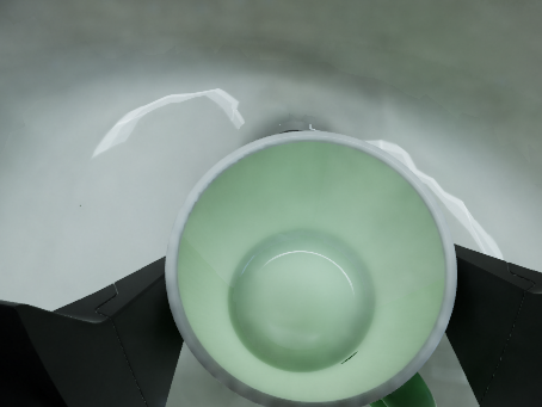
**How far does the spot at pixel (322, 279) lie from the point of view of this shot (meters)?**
approximately 0.161 meters

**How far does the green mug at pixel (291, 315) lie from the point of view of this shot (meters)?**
approximately 0.155 meters

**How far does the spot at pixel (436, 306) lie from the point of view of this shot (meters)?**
approximately 0.081 meters

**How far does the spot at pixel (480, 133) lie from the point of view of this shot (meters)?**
approximately 0.170 meters

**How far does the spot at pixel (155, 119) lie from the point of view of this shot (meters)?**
approximately 0.203 meters

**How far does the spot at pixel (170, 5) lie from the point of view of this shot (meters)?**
approximately 0.176 meters

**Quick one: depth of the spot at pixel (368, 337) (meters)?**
approximately 0.135 meters

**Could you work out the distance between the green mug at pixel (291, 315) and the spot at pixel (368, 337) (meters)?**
approximately 0.037 meters

